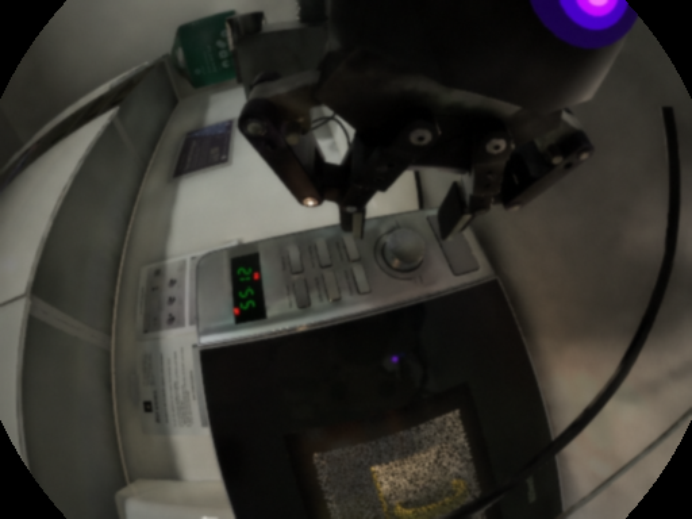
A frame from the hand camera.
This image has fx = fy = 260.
<question>What's the depth to pixel (335,96)?</question>
<answer>Along the camera's viewing axis, pixel (335,96) is 0.06 m out.</answer>
<question>Do you think pixel (573,223) or pixel (488,404) is closer to the camera?</question>
<answer>Comparing pixel (573,223) and pixel (488,404), the smaller distance from the camera belongs to pixel (573,223).</answer>
<question>How much distance separates the camera from pixel (554,418)?</question>
<answer>The estimated depth of pixel (554,418) from the camera is 0.14 m.</answer>
<question>Based on this photo, what's the distance between pixel (554,418) and pixel (281,283)?</question>
<answer>As the crow flies, pixel (554,418) to pixel (281,283) is 0.25 m.</answer>
<question>Which one is farther, camera-wise: pixel (342,88) or pixel (281,283)?</question>
<answer>From the camera's viewpoint, the farther of pixel (342,88) and pixel (281,283) is pixel (281,283).</answer>
